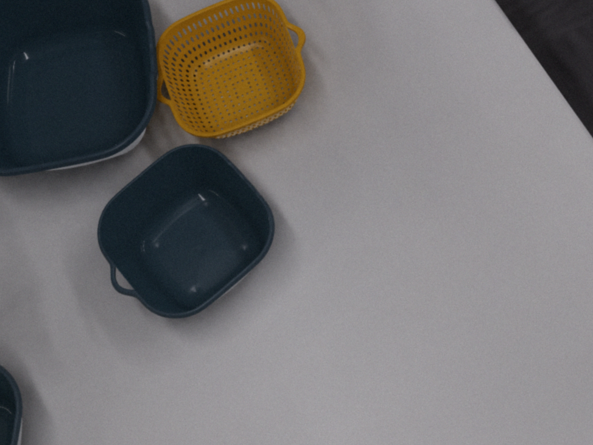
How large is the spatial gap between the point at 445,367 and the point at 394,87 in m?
0.292

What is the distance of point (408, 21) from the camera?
136.7 centimetres

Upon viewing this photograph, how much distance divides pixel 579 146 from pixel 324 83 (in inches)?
10.42

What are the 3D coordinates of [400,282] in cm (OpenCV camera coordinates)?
(9.9, 5.7, 127.5)

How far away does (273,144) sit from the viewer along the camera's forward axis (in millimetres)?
1351

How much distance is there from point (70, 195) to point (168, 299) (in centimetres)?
16.6

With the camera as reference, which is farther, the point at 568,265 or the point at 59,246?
the point at 59,246

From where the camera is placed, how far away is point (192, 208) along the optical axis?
1342mm

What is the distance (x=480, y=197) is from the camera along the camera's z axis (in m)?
1.287

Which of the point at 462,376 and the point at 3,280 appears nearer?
the point at 462,376

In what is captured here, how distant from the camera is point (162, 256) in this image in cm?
133.1

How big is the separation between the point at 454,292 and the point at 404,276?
50 mm

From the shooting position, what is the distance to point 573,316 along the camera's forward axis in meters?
1.231

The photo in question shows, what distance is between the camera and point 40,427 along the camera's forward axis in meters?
1.299

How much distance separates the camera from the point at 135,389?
50.89 inches

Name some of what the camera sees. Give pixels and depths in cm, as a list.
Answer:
- small blue basin [211,220]: 133.4 cm
- small yellow basket [265,114]: 129.6 cm

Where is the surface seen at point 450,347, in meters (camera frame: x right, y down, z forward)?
(0.143, 0.116, 1.244)
